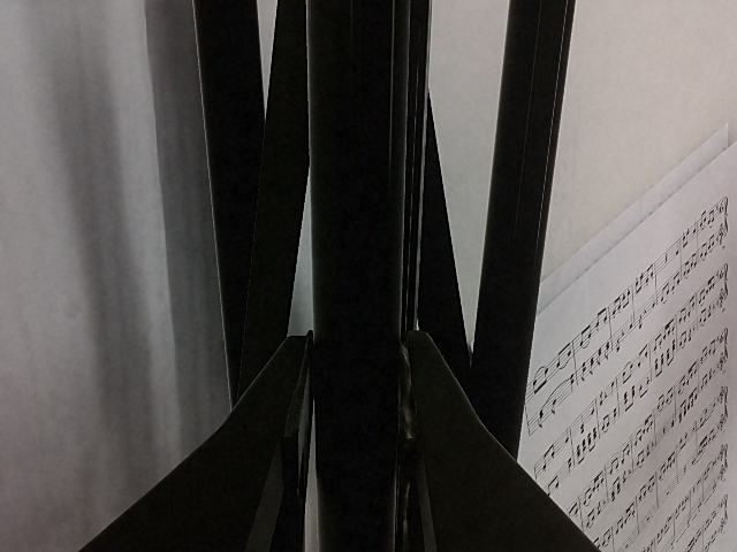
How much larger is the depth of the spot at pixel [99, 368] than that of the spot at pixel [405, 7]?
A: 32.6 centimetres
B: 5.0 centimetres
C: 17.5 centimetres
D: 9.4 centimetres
D: 9.4 centimetres
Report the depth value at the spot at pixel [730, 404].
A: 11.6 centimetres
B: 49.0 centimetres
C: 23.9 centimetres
B: 49.0 centimetres
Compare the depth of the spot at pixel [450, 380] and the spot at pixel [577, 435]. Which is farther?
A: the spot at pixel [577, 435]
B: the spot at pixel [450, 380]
A: the spot at pixel [577, 435]
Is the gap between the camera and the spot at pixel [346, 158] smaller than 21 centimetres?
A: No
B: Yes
B: Yes
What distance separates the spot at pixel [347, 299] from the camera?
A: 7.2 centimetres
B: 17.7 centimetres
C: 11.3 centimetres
C: 11.3 centimetres
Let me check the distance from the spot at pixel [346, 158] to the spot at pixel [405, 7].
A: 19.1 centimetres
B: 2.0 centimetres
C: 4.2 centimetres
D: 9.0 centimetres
B: 2.0 centimetres
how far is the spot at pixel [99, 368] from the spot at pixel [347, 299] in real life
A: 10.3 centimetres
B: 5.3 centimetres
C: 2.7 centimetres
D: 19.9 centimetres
A: 10.3 centimetres
